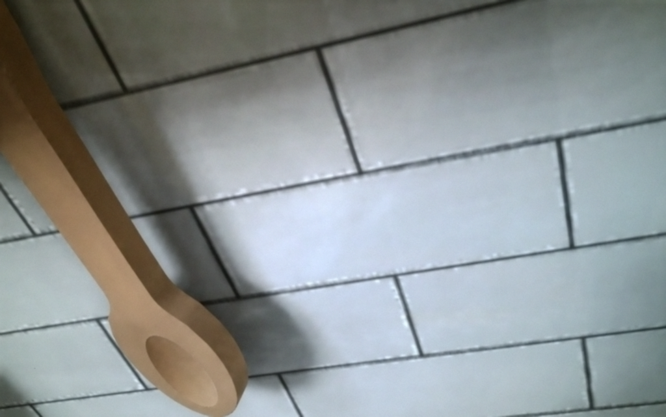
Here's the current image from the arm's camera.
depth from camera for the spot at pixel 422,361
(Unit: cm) The spot at pixel 422,361 sits about 23.0 centimetres away.
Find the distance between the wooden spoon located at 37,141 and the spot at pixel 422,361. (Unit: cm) It comes to 13.6 centimetres.
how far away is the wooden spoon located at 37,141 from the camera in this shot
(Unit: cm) Roughly 15.4 centimetres.
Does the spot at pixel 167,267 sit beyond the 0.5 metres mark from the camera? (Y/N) N
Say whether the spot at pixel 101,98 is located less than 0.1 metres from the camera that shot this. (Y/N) N
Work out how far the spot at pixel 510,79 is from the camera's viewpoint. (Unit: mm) Depth: 163 millimetres.
